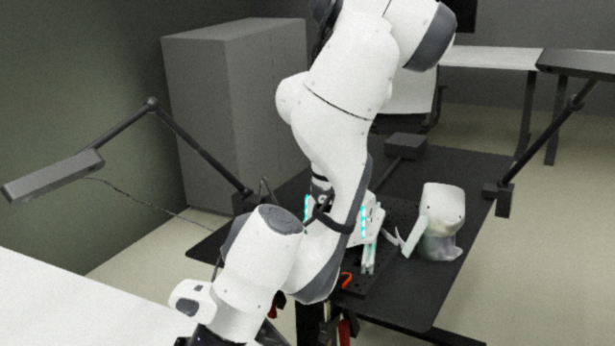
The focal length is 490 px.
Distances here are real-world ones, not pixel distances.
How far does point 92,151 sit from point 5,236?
1580mm

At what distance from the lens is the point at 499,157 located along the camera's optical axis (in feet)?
5.546

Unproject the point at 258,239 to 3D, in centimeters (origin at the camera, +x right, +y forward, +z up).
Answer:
(-6.4, 64.0, -8.7)

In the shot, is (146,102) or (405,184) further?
(405,184)

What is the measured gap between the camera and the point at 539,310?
2.174m

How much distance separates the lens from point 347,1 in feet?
2.168

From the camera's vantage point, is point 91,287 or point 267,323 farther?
point 91,287

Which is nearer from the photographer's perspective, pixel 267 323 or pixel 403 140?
pixel 267 323

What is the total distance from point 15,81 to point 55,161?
1.348 feet

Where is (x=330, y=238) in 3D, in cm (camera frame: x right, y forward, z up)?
(3.3, 72.4, -9.7)

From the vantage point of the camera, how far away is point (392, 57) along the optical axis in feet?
2.056

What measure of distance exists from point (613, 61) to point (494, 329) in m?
1.593

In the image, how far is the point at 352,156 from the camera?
2.189 ft

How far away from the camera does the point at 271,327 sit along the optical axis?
0.745 metres

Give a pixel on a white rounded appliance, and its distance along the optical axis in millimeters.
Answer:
(433, 222), 1059 millimeters

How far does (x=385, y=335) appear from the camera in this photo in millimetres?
2076

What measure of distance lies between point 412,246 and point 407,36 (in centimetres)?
56.3

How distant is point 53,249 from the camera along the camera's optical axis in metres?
2.393
